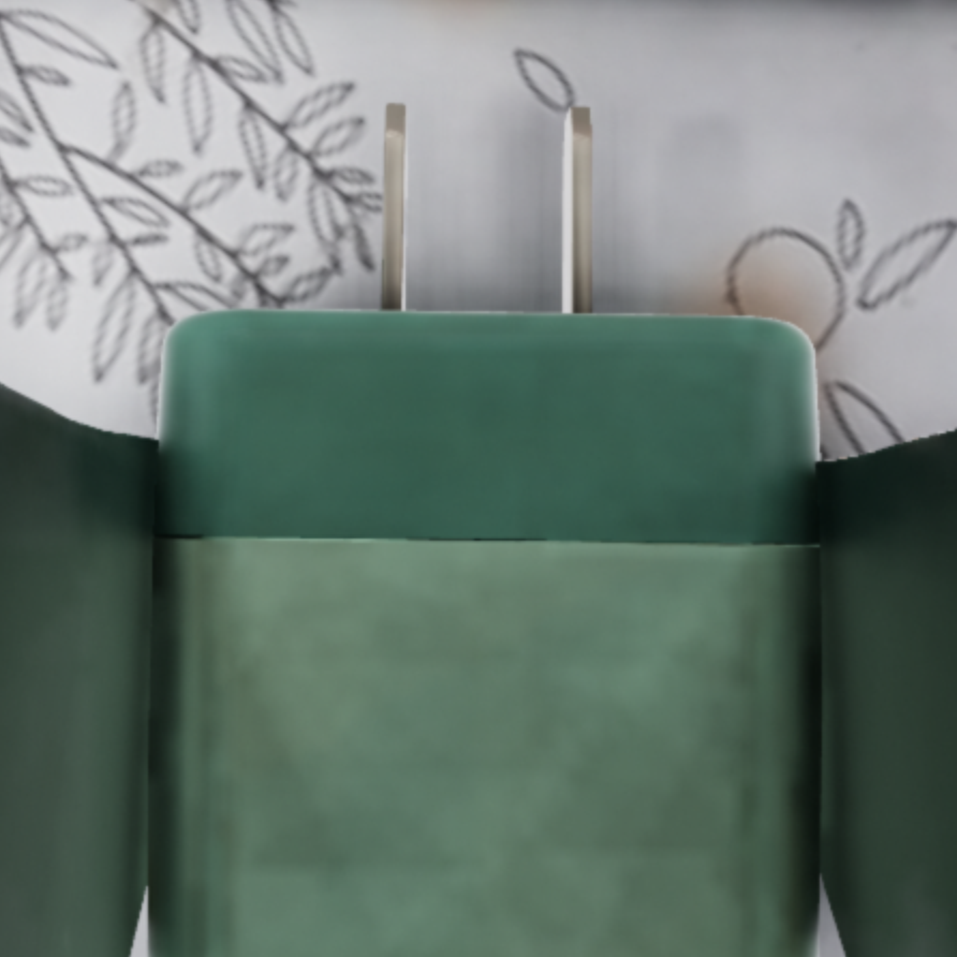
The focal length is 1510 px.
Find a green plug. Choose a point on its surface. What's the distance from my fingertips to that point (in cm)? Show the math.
Where the fingertips would meet: at (481, 450), depth ≈ 10.7 cm
Green plug: at (539, 664), depth ≈ 8.8 cm
Ahead = object depth - fingertip depth = 8.8 - 10.7 = -1.9 cm
Right of the fingertips ≈ 0.3 cm
Down from the fingertips ≈ 1.1 cm
Straight-line distance = sqrt(ahead^2 + right^2 + down^2) = sqrt((-1.9)^2 + 0.3^2 + 1.1^2) = 2.2 cm
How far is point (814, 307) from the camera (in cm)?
11.9
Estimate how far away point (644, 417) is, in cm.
9.0
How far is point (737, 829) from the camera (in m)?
0.087
